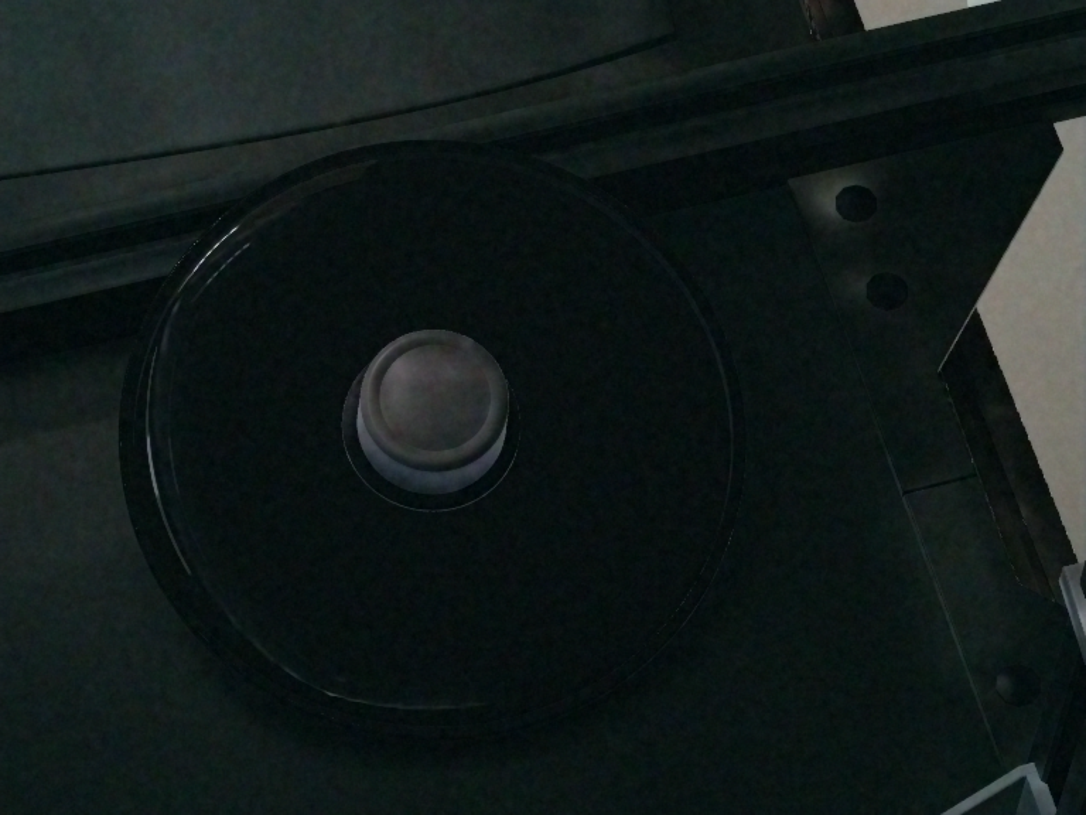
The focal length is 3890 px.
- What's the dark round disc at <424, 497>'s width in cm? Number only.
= 11.8
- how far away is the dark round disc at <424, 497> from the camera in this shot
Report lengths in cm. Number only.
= 72.2
